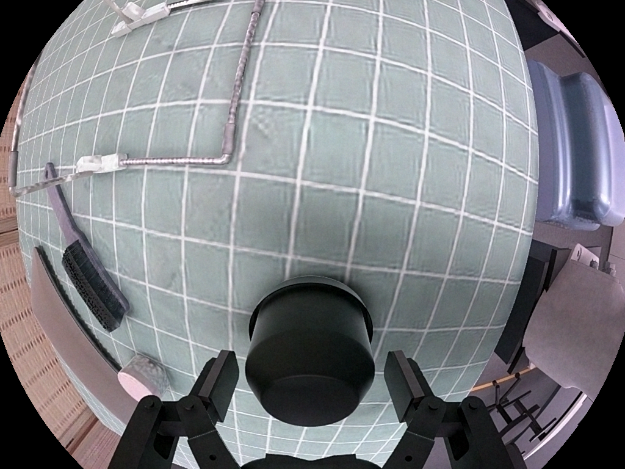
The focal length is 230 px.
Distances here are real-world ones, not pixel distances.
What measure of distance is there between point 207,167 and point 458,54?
0.209 meters

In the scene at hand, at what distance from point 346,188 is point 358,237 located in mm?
32

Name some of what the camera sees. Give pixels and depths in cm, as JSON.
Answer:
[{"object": "black dome", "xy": [317, 338], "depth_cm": 9.1}, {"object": "small jar", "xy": [140, 361], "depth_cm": 15.7}, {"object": "brush", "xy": [95, 282], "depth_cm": 13.2}]

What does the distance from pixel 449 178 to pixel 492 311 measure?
13.5 cm

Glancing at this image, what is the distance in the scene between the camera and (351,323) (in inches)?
4.27

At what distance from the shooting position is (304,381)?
0.264ft

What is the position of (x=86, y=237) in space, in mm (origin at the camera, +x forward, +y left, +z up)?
(139, 217, -3)

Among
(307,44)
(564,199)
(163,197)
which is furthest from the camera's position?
(564,199)

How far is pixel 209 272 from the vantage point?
0.145 meters

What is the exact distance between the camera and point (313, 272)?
145mm

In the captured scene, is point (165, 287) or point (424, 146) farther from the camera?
point (165, 287)

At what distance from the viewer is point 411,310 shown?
0.498 feet

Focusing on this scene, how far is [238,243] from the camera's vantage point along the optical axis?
5.55 inches

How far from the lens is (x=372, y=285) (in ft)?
0.482

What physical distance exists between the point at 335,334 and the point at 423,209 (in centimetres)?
9.7

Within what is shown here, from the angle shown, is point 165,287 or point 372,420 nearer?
point 165,287

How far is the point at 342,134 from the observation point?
0.417ft

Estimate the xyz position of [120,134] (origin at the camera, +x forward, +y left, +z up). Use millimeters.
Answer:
(123, 155, 81)
